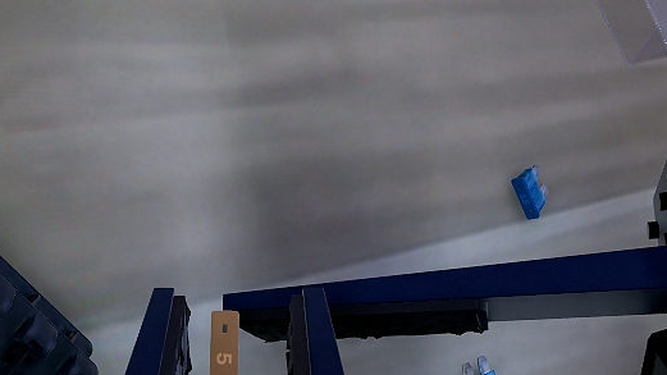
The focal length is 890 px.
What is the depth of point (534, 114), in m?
0.38
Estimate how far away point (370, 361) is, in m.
0.32
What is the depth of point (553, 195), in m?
0.38
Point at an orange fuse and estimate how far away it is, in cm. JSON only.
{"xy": [224, 361], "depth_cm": 17.1}
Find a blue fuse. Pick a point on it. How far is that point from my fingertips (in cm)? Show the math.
Where the fingertips would meet: at (239, 353), depth ≈ 16.4 cm
Blue fuse: at (522, 182), depth ≈ 36.2 cm
Forward = object depth − fingertip depth = 36.2 − 16.4 = 19.8 cm
Right of the fingertips ≈ 11.1 cm
Down from the fingertips ≈ -4.2 cm
Distance = √(forward² + right² + down²) = √(19.8² + 11.1² + (-4.2)²) = 23.1 cm
